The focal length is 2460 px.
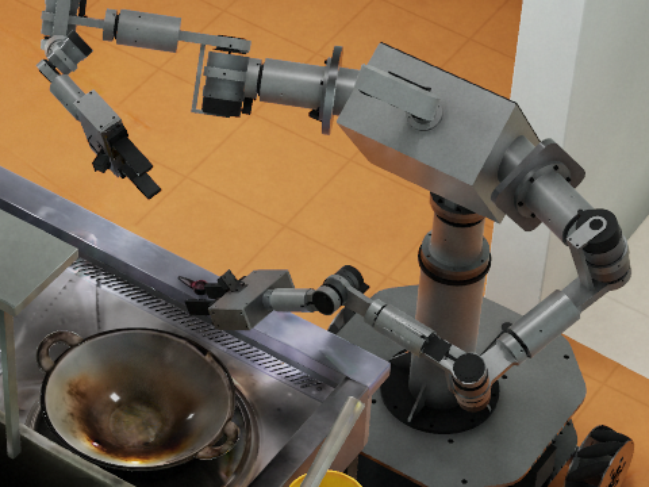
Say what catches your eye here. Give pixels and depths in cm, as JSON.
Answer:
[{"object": "metal wok", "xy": [142, 391], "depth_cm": 444.6}]

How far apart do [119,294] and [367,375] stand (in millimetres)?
518

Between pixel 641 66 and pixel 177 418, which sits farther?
pixel 641 66

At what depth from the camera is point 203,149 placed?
6083 millimetres

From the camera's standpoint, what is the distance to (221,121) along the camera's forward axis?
6162mm

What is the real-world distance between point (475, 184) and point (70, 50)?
2.451ft

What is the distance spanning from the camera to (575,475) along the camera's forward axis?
17.084 feet

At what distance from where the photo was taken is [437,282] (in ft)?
15.851

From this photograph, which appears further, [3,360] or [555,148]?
[555,148]

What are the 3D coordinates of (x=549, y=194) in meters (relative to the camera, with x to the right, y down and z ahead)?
(0.397, -0.087, 4.341)

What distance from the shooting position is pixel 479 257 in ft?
15.860

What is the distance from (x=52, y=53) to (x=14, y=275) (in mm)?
732

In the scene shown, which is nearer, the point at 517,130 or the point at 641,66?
the point at 517,130

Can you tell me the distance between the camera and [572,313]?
4282 millimetres

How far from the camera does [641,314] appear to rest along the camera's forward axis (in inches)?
226.64

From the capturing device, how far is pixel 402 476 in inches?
203.60

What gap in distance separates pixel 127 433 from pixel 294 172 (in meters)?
1.760

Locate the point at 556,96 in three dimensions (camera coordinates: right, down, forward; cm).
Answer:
(48.2, -30.5, 512.3)
